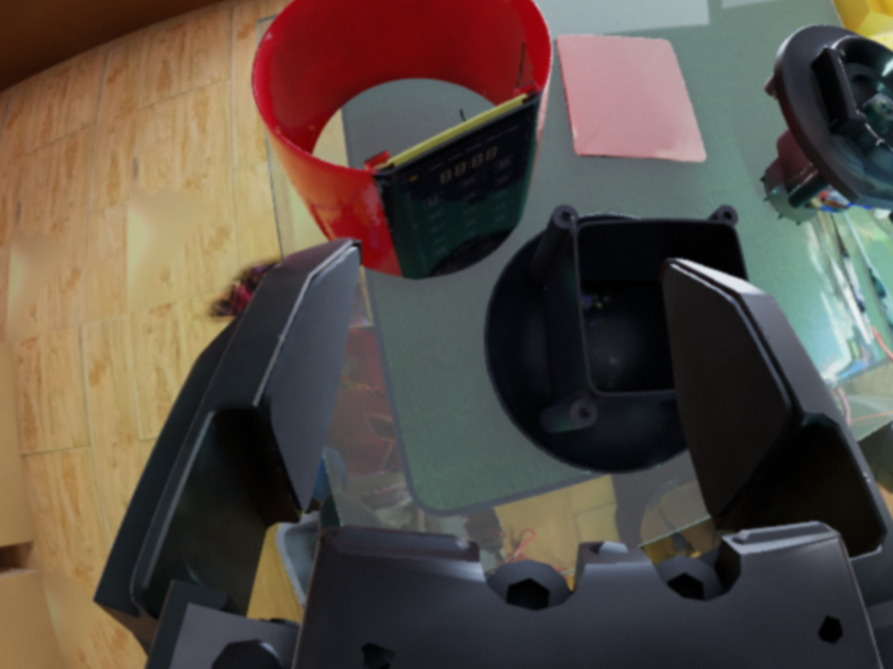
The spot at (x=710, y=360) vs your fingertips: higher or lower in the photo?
The spot at (x=710, y=360) is lower in the photo.
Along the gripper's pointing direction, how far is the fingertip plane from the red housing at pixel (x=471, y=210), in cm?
Approximately 22.5cm.
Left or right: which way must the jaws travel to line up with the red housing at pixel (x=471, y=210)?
Left, judging by the image.
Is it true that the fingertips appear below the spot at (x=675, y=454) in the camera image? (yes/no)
No.
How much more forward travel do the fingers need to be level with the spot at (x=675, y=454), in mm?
125mm more.
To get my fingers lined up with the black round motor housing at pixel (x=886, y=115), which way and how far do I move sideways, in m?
Maybe 0.282m to the right.
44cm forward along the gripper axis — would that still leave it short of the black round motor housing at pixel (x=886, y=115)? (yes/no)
no
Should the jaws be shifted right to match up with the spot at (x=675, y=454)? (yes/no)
yes
